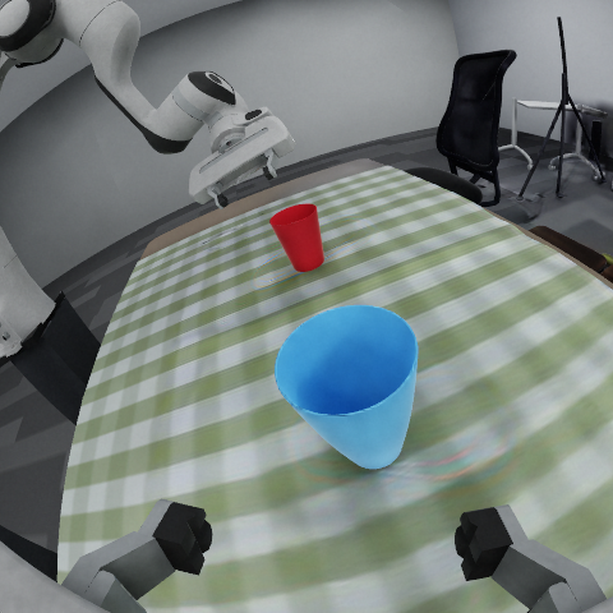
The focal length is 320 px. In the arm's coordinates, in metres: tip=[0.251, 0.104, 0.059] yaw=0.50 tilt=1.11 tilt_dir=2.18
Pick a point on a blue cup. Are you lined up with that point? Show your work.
Blue cup: at (331, 363)
Spot straight below the gripper: (382, 560)
Gap right in the image ≈ -0.018 m
Gap up in the image ≈ 0.118 m
Image right, in the arm's axes = (cos(yaw), sin(yaw)) = (cos(0.50), sin(0.50)) = (0.878, 0.479)
Image up, in the arm's axes = (-sin(yaw), cos(yaw)) = (-0.479, 0.878)
Move = gap right × image right + gap up × image up = -0.018 × (0.878, 0.479) + 0.118 × (-0.479, 0.878) = (-0.072, 0.095) m
Target = tip + move = (0.251, 0.104) + (-0.072, 0.095) = (0.179, 0.199) m
Distance to move = √((-0.072)² + 0.095²) = 0.119 m
Lined up (within 0.02 m)? 0.119 ≥ 0.02, so no
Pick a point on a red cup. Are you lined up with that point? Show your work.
Red cup: at (304, 247)
Spot straight below the gripper: (382, 560)
Gap right in the image ≈ -0.072 m
Gap up in the image ≈ 0.352 m
Image right, in the arm's axes = (cos(yaw), sin(yaw)) = (cos(0.50), sin(0.50)) = (0.878, 0.479)
Image up, in the arm's axes = (-sin(yaw), cos(yaw)) = (-0.479, 0.878)
Move = gap right × image right + gap up × image up = -0.072 × (0.878, 0.479) + 0.352 × (-0.479, 0.878) = (-0.232, 0.275) m
Target = tip + move = (0.251, 0.104) + (-0.232, 0.275) = (0.019, 0.379) m
Distance to move = √((-0.232)² + 0.275²) = 0.360 m
Lined up (within 0.02 m)? 0.360 ≥ 0.02, so no
